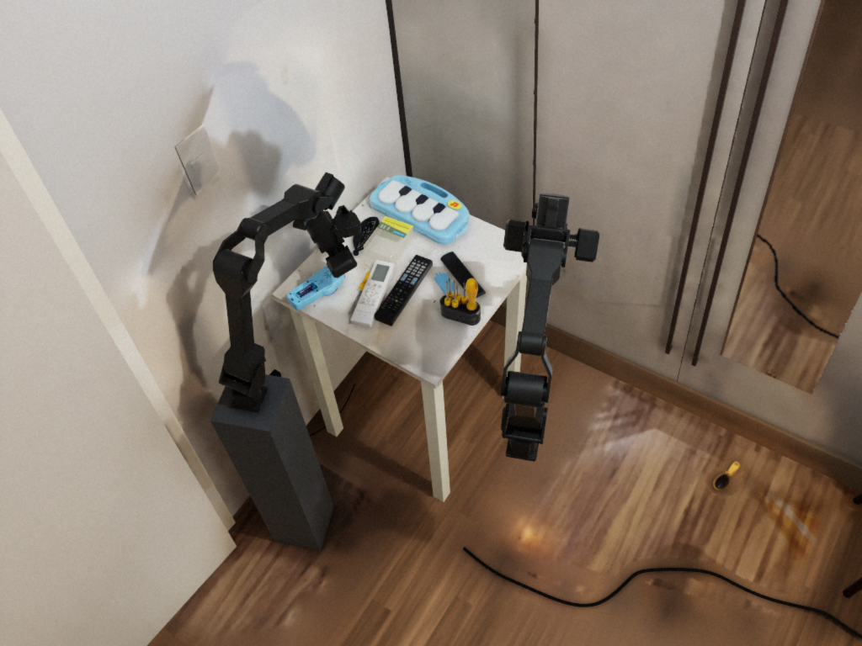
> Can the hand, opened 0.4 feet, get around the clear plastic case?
Yes.
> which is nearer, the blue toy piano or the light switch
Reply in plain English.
The light switch is in front.
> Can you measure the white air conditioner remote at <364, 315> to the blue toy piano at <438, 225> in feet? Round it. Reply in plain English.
1 foot
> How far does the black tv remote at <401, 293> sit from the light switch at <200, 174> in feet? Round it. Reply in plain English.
~2 feet
